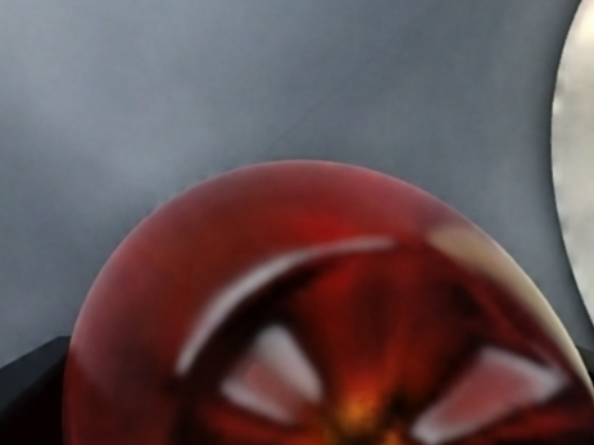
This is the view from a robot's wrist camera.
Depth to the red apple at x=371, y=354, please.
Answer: I'd estimate 2.4 inches.
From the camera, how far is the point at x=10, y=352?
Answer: Somewhere near 5.4 inches.
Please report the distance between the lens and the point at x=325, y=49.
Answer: I'd estimate 6.1 inches.
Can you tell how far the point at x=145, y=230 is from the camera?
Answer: It's roughly 3.4 inches from the lens.
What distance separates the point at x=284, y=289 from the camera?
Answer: Somewhere near 2.6 inches.
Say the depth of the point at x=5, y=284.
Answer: Around 5.4 inches.
